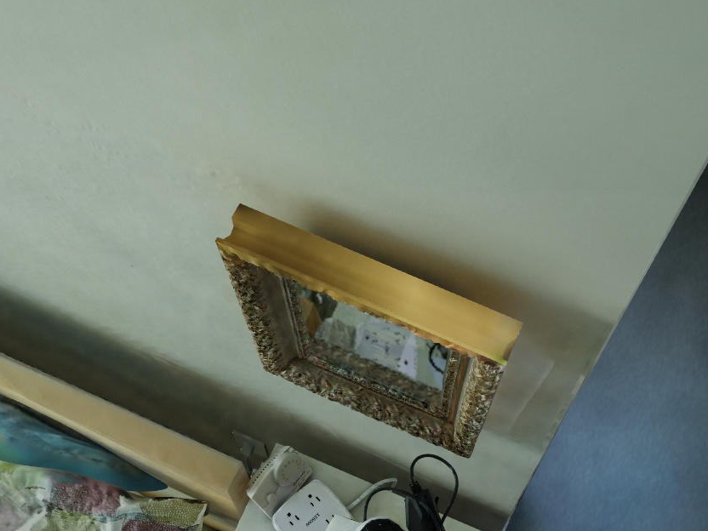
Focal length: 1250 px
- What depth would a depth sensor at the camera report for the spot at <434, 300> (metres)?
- 1.19 meters
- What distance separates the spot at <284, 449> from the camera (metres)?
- 2.02 meters
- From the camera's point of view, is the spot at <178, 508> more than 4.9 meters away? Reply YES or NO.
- NO
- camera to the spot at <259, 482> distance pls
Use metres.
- 2.00 meters
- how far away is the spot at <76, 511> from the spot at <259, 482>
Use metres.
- 0.32 meters
